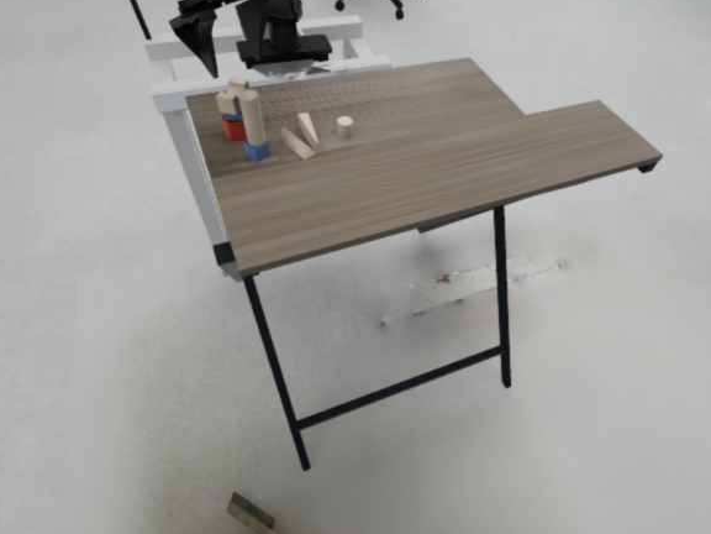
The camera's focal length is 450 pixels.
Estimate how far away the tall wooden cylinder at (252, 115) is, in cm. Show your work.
Real size ≈ 9.3 cm
Edges: (247, 89), (258, 145)
Size in the image = √((258 - 247)² + (145 - 89)²) = 57 px
Depth = focal length × real size / size in the image = 450 × 9.3 / 57 = 73.4 cm
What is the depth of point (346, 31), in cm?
114.4
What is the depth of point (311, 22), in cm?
111.6
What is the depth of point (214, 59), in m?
0.621
